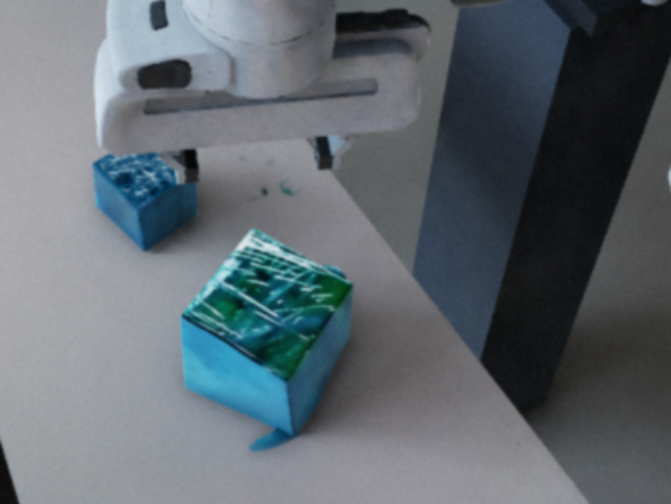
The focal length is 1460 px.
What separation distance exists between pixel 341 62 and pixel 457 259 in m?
0.747

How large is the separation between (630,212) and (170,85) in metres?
1.335

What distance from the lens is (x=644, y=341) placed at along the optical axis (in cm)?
195.0

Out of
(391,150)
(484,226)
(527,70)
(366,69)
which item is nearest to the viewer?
(366,69)

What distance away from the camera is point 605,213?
1.529 metres

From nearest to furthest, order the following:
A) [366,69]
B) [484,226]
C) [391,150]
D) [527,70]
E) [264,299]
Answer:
[366,69] → [264,299] → [527,70] → [484,226] → [391,150]

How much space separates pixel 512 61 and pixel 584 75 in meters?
0.069

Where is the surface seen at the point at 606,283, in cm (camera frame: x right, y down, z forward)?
(37.0, 4.3, 199.8)

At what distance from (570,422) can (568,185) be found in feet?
1.762

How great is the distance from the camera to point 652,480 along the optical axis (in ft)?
6.025

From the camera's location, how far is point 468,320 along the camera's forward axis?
64.38 inches

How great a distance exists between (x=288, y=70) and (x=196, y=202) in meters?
0.299

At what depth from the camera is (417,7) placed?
89.20 inches

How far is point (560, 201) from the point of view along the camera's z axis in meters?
1.444

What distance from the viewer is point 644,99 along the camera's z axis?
1374 millimetres

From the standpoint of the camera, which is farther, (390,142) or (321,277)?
(390,142)

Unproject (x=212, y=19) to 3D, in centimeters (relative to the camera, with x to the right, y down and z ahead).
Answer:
(-6.7, -12.7, 80.1)

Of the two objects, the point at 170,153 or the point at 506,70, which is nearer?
the point at 170,153

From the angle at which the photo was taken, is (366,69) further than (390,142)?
No

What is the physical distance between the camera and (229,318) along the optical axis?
97.2 centimetres

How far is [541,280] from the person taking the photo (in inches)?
61.92

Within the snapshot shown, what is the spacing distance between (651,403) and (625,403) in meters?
0.033

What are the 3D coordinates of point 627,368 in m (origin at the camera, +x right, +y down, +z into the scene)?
(0.384, 0.153, 1.926)
